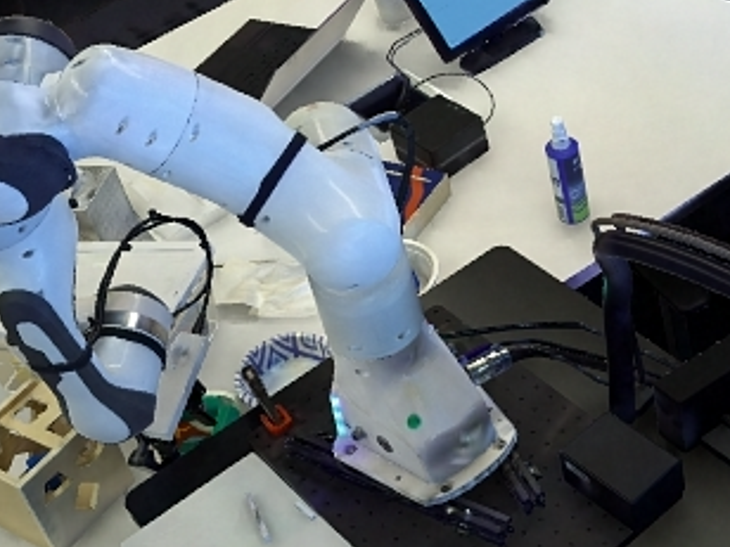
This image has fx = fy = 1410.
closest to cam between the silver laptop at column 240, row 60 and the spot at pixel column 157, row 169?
spot at pixel column 157, row 169

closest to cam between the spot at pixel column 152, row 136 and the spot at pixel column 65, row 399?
spot at pixel column 152, row 136

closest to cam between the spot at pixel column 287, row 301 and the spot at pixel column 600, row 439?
spot at pixel column 600, row 439

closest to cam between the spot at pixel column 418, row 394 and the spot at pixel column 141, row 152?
spot at pixel column 141, row 152

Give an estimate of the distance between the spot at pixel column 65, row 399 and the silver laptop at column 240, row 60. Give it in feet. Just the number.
4.1

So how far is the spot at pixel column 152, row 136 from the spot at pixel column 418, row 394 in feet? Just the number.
1.4

